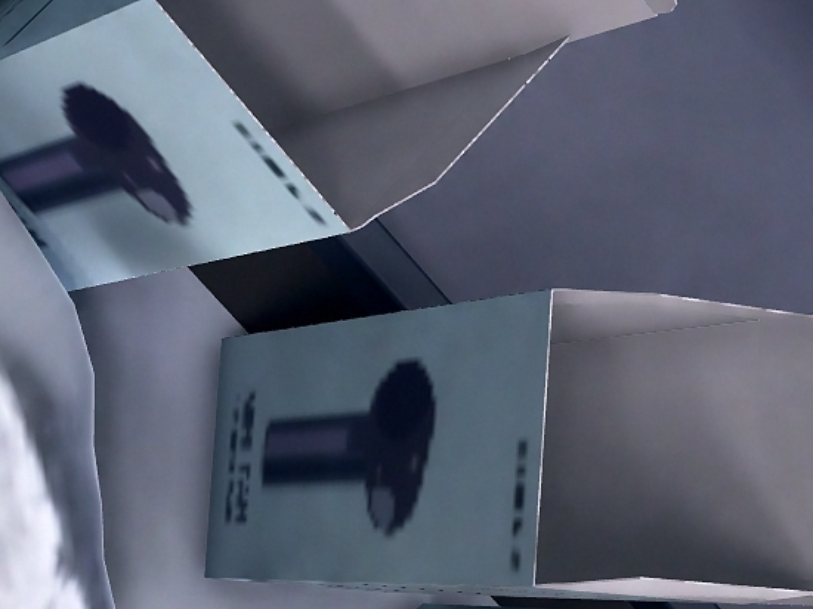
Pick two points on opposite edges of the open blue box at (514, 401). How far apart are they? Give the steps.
True size ≈ 7.1 cm
Endpoints: (508, 595), (518, 294)
Size in the image = √((518 - 508)² + (595 - 294)²) = 301 px
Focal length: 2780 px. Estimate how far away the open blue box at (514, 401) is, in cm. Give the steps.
Depth = focal length · true size / size in the image = 2780 · 7.1 / 301 = 65.6 cm
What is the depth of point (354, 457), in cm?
72.1
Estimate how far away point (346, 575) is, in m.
0.719
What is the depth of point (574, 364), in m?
0.742
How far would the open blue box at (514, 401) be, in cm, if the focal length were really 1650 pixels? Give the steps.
Depth = focal length · true size / size in the image = 1650 · 7.1 / 301 = 38.9 cm
